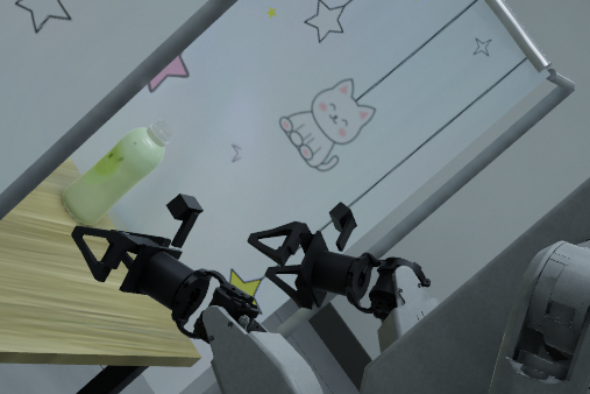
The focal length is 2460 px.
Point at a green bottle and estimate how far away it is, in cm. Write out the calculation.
Location: (93, 198)
Edges: (71, 214), (168, 124)
Apparent size = sqrt((168 - 71)^2 + (214 - 124)^2) = 132 px
Physical size: about 20.3 cm
Depth = focal length * physical size / apparent size = 2460 * 20.3 / 132 = 378.3 cm
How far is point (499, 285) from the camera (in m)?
3.03
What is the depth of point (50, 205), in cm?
375.3
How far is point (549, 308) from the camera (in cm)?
286.1
